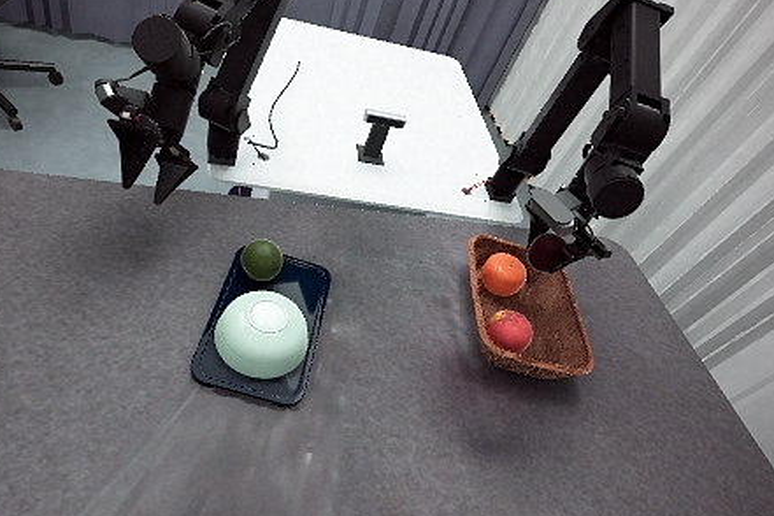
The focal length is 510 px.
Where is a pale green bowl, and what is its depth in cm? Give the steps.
Location: (251, 329)
Endpoints: (214, 335), (307, 335)
Span in the image = 307 - 214 = 93 px
Real span ~ 13.0 cm
Distance from the camera = focal length * real span / span in the image = 510 * 13.0 / 93 = 71.3 cm
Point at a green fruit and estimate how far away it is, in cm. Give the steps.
Location: (265, 251)
Endpoints: (247, 245), (277, 275)
Span in the image = sqrt((277 - 247)**2 + (275 - 245)**2) = 42 px
Real span ~ 6.5 cm
Distance from the camera = focal length * real span / span in the image = 510 * 6.5 / 42 = 78.9 cm
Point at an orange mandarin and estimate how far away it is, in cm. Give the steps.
Location: (513, 274)
Endpoints: (488, 259), (518, 289)
Span in the image = sqrt((518 - 488)**2 + (289 - 259)**2) = 42 px
Real span ~ 7.5 cm
Distance from the camera = focal length * real span / span in the image = 510 * 7.5 / 42 = 91.1 cm
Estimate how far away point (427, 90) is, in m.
1.398
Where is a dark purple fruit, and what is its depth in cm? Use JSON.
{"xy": [541, 260], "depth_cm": 83.7}
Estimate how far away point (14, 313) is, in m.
0.682
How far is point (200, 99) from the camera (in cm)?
87.1
